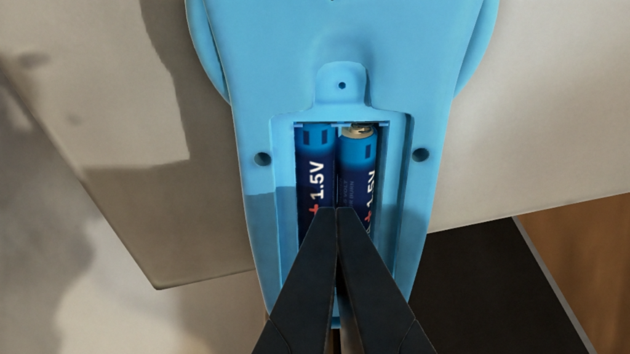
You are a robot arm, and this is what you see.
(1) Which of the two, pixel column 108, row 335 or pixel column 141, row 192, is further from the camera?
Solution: Pixel column 108, row 335.
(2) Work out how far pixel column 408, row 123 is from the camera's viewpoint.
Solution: ~11.0 centimetres.
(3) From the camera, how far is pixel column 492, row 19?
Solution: ~9.9 centimetres.
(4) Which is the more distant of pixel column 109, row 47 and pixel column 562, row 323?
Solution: Pixel column 562, row 323.
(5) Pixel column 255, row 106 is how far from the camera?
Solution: ~10.5 centimetres.
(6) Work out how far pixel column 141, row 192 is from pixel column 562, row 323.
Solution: ~28.1 centimetres.
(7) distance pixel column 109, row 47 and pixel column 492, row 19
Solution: ~9.9 centimetres.
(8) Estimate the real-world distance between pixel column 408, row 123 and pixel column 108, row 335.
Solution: ~19.8 centimetres.
